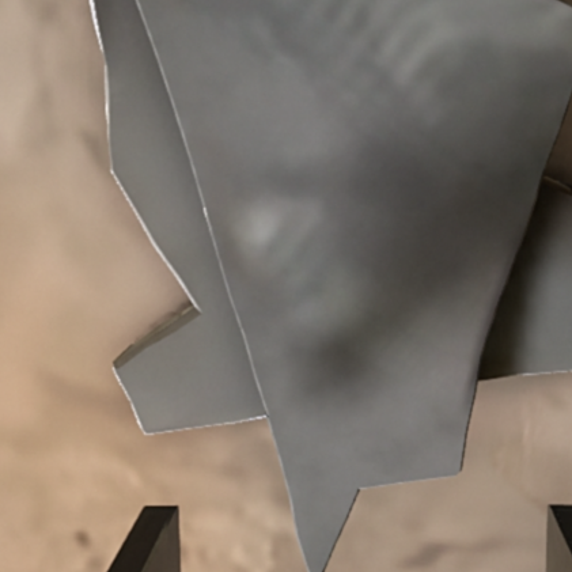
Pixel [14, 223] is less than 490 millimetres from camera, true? yes
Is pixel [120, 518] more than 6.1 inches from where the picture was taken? yes
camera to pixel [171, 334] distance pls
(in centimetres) about 22.8 centimetres
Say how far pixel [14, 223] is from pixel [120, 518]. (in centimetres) about 11.2 centimetres
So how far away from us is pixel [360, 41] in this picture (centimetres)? about 17.0 centimetres
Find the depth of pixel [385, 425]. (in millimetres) about 207 millimetres
